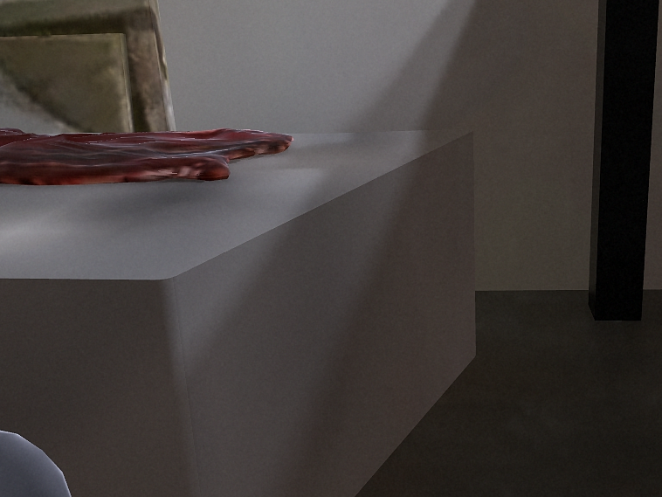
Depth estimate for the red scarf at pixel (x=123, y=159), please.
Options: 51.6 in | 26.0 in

26.0 in

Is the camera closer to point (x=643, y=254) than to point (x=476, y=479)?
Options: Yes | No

No

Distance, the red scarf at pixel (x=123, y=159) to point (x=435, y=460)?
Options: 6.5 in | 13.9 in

13.9 in

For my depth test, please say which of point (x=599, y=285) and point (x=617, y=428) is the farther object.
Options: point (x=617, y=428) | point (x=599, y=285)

point (x=599, y=285)

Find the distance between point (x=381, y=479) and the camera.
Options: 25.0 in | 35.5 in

25.0 in

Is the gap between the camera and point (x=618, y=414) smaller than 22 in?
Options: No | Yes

No

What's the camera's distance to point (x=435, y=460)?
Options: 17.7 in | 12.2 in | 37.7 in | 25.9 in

25.9 in

